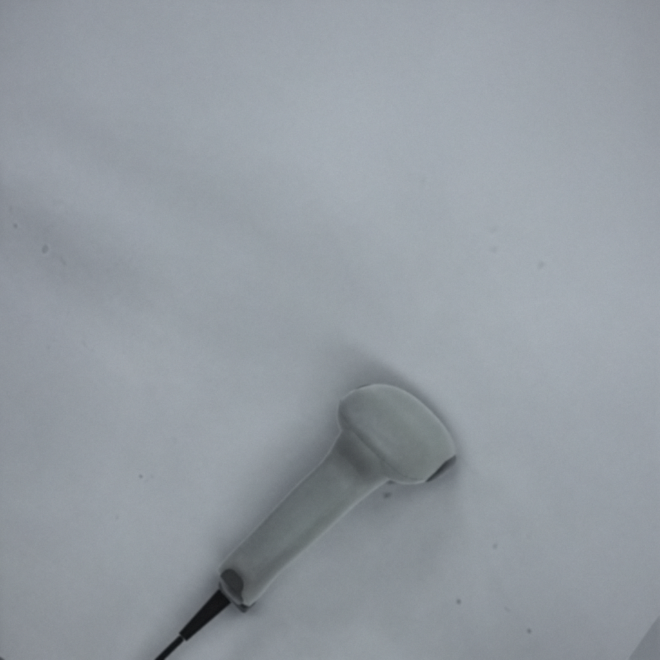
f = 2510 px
Query: Estimate the camera's range to pixel (256,122). Report lengths in m.
Result: 1.56 metres
Query: I need to know if the barcode scanner at pixel (401,450) is closer than 1 metre to the camera. Answer yes or no.
Result: no
Query: I want to know how far the barcode scanner at pixel (401,450) is from pixel (34,11). Report lengths in m.
Result: 0.39 metres
Query: What's the depth to pixel (259,196)? Report lengths in m.
Result: 1.55 metres
